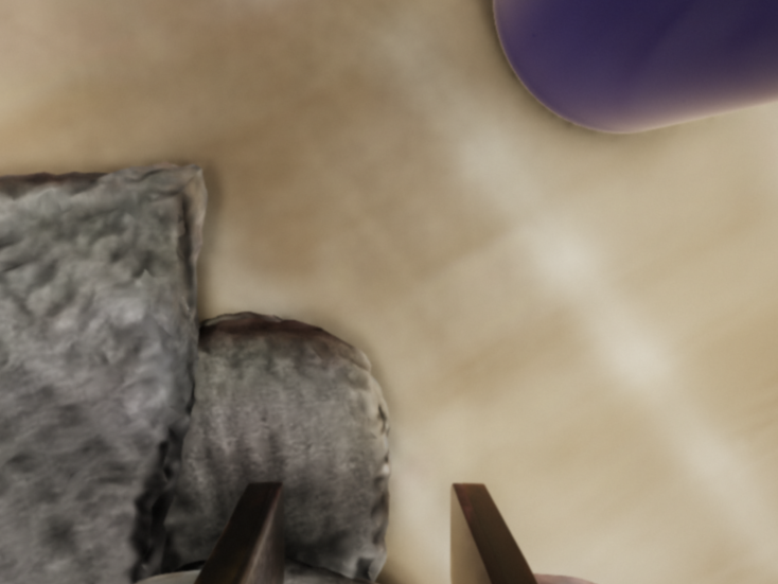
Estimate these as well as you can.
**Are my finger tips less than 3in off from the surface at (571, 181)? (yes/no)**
no

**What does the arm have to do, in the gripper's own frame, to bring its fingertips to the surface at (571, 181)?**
right 2.0in, up 2.9in, forward 0.8in

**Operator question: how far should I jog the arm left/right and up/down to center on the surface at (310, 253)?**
left 0.5in, up 2.2in

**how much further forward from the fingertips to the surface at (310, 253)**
around 0.6in

